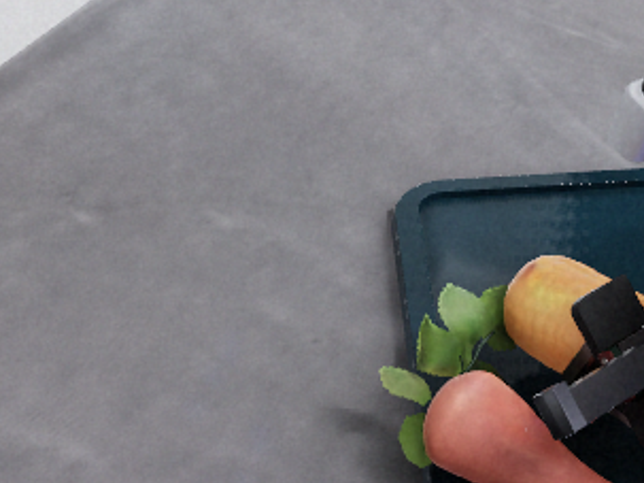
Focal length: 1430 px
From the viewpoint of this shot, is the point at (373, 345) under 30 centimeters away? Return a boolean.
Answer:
false
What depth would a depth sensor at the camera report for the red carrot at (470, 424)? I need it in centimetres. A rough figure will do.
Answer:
54 centimeters
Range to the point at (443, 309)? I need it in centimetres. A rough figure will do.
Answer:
58 centimeters
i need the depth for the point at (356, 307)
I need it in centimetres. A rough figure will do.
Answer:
67 centimeters
